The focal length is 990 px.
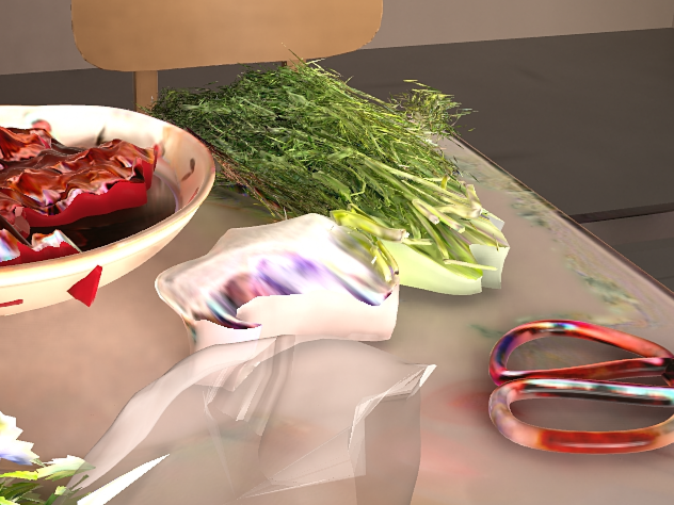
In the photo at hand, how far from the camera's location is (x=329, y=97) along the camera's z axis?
1.972 feet

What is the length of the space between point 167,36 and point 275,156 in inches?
30.09

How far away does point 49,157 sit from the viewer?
548 mm

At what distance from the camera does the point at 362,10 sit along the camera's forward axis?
1.312 metres

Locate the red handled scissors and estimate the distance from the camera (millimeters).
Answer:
(654, 361), 431 millimeters

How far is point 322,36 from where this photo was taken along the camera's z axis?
133.8 centimetres

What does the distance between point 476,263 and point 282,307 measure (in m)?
0.111

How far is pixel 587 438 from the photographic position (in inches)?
14.97

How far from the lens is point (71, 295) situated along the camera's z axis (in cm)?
43.4

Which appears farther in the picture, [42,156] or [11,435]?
[42,156]

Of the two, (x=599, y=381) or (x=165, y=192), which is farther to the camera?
(x=165, y=192)

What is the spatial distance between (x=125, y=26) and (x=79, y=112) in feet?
2.261

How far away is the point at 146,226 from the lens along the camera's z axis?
496 millimetres

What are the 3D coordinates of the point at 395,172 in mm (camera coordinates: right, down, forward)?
(31, -43, 522)

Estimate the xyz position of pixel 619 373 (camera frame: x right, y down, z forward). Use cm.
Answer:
(12.1, 5.2, 42.7)

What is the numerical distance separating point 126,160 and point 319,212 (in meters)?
0.109

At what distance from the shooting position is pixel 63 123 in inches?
23.62

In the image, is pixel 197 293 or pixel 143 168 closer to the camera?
pixel 197 293
